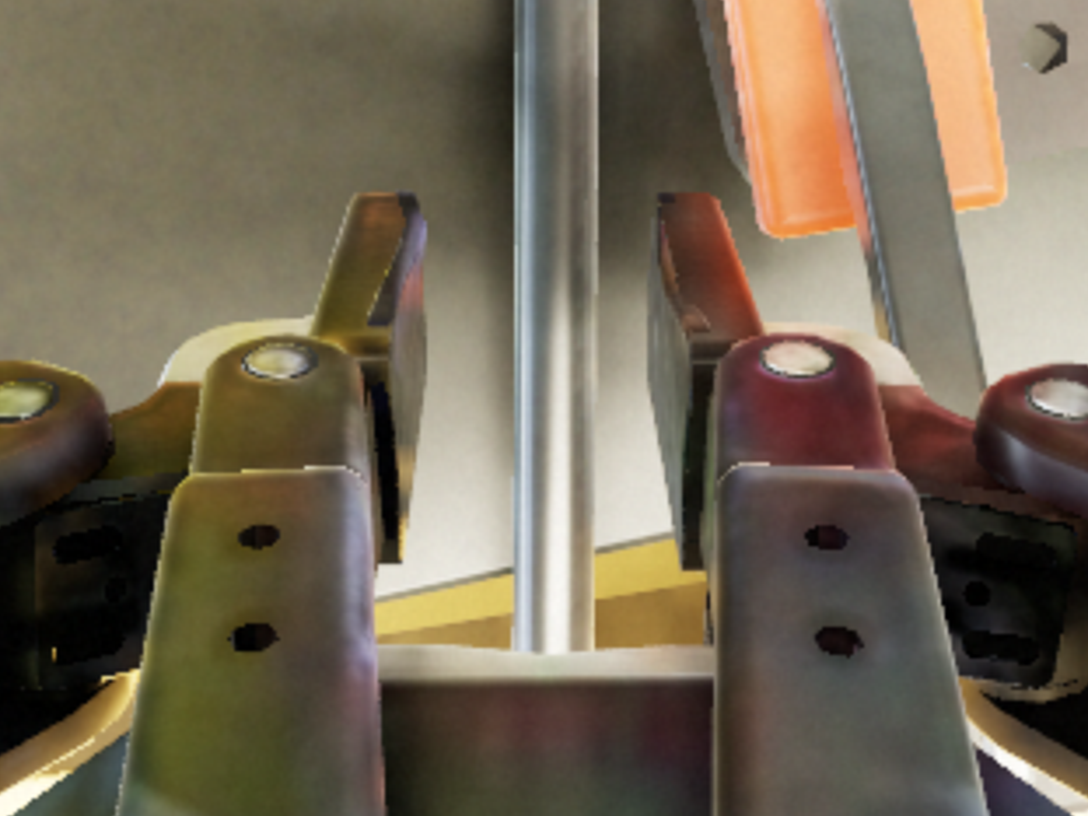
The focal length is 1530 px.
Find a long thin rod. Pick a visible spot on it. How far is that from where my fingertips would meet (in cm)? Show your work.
Where the fingertips would meet: pixel (539, 277), depth: about 16.1 cm
Long thin rod: pixel (540, 106), depth: about 18.2 cm
Forward = object depth - fingertip depth = 18.2 - 16.1 = 2.1 cm
Right of the fingertips: about 0.0 cm
Down from the fingertips: about -1.9 cm
Straight-line distance = sqrt(forward^2 + right^2 + down^2) = sqrt(2.1^2 + 0.0^2 + (-1.9)^2) = 2.8 cm
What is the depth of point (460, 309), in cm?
19.3
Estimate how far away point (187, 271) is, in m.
0.193
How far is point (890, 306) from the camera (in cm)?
15.5
